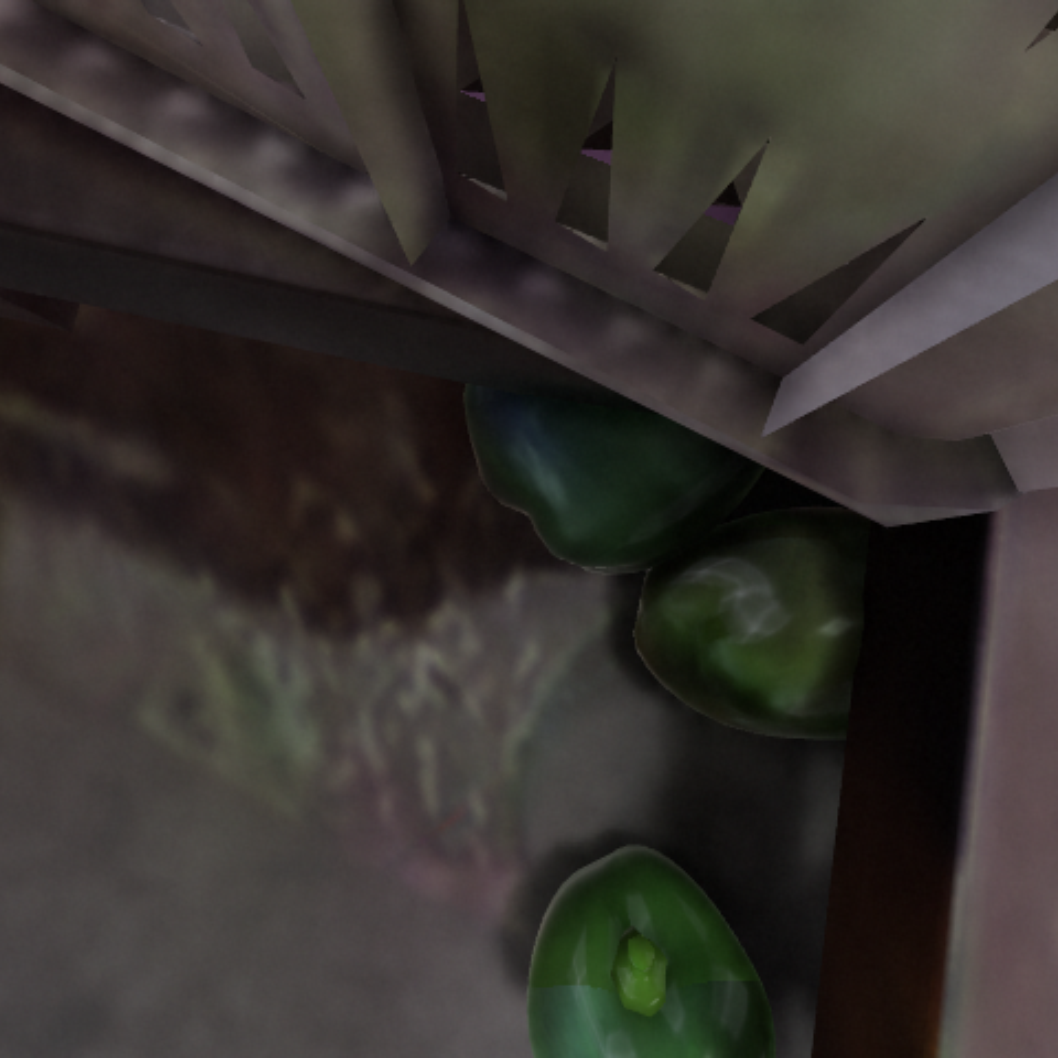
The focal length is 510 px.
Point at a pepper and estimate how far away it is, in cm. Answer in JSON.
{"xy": [627, 463], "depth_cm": 14.2}
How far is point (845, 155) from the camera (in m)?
0.048
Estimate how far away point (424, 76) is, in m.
0.061
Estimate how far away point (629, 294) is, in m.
0.086
